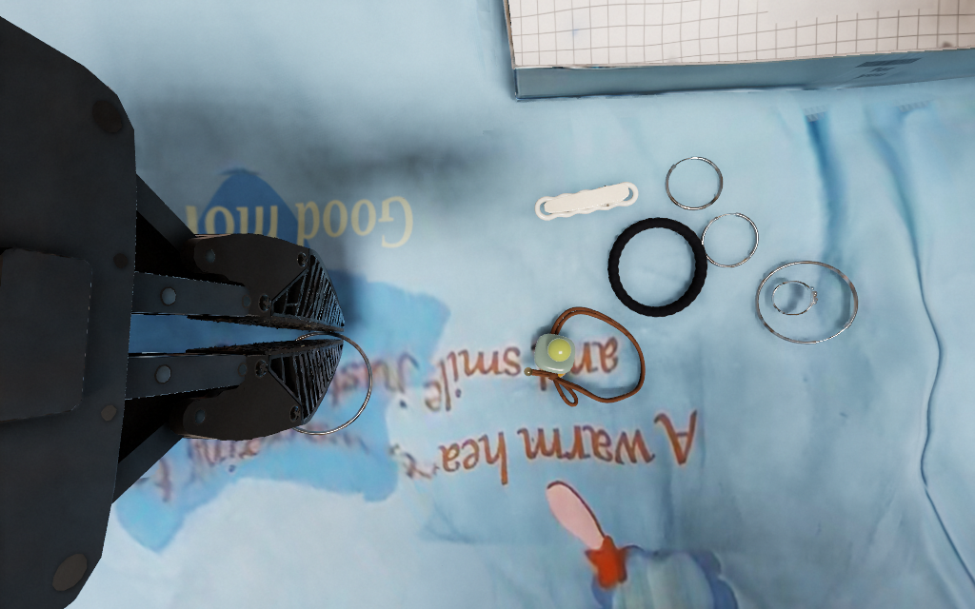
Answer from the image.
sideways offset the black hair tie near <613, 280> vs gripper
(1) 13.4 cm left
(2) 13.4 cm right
2

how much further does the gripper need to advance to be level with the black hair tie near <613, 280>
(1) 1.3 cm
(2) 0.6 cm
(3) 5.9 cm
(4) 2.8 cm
3

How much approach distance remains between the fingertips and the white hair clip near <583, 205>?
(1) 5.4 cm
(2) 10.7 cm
1

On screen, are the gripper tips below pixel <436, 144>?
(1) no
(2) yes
2

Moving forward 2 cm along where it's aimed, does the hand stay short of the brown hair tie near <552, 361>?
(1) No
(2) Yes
2

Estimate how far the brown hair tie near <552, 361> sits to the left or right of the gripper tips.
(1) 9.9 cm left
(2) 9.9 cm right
2

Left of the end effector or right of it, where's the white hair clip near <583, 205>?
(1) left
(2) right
2

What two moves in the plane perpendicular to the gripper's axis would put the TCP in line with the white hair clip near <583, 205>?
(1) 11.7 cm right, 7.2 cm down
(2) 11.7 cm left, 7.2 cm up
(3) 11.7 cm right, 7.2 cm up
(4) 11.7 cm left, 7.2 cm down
3

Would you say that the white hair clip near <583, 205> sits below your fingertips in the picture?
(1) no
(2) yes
1

